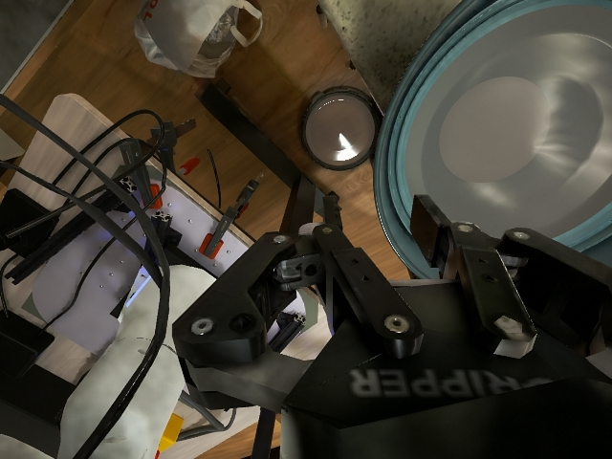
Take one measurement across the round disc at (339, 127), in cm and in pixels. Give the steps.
Real size ~ 30.0 cm
Edges: (330, 170), (348, 89)
Apparent size = sqrt((348 - 330)**2 + (170 - 89)**2) = 83 px
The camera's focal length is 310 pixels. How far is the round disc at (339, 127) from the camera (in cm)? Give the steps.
Depth = focal length * real size / apparent size = 310 * 30.0 / 83 = 112.0 cm
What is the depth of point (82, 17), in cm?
109.0
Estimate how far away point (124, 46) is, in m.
1.12
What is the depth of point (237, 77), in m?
1.14
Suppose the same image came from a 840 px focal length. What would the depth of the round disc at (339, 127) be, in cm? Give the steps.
Depth = focal length * real size / apparent size = 840 * 30.0 / 83 = 303.6 cm
